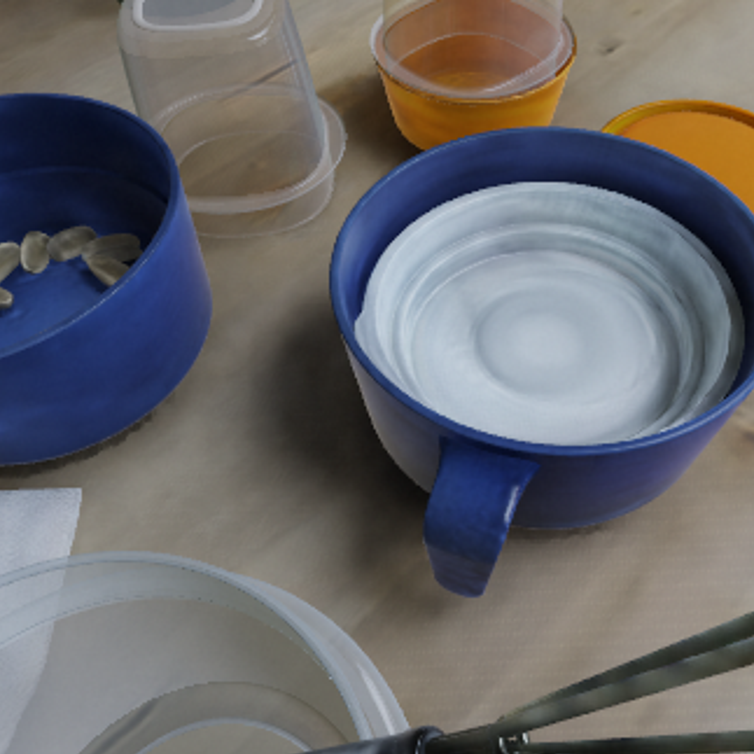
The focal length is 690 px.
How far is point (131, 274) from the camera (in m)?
0.16
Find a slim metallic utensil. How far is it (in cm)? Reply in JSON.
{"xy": [426, 752], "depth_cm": 7.6}
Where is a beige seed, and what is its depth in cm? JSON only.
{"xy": [57, 250], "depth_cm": 23.1}
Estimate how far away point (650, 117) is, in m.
0.26
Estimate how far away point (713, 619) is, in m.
0.17
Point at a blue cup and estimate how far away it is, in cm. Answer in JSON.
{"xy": [538, 489], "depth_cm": 15.1}
